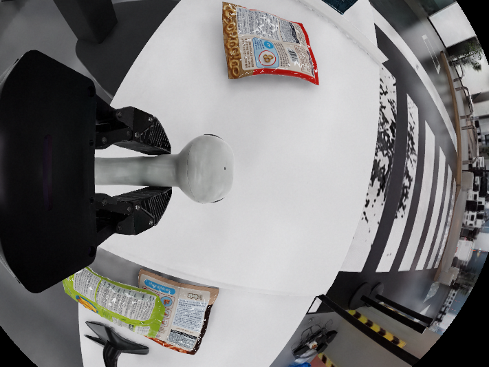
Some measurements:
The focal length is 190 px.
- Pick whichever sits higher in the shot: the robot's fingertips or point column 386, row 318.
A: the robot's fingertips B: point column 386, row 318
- A
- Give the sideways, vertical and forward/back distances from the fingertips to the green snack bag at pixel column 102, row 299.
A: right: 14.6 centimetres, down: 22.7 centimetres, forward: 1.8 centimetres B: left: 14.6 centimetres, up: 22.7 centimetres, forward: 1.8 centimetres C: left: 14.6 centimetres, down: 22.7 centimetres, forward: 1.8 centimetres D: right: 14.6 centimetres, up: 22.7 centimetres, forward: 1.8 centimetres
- C
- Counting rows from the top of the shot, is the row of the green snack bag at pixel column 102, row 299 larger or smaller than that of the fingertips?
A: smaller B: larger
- B
